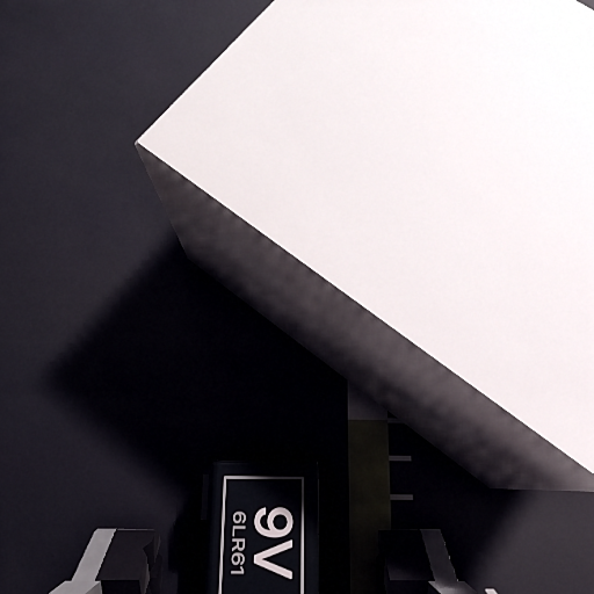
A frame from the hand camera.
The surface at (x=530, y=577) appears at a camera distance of 0.14 m.
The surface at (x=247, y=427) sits 0.16 m from the camera.
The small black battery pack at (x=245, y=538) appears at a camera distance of 0.13 m.
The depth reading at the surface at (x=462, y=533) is 0.15 m.
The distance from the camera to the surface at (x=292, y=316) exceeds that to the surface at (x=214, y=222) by 0.02 m.
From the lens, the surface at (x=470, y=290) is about 0.10 m away.
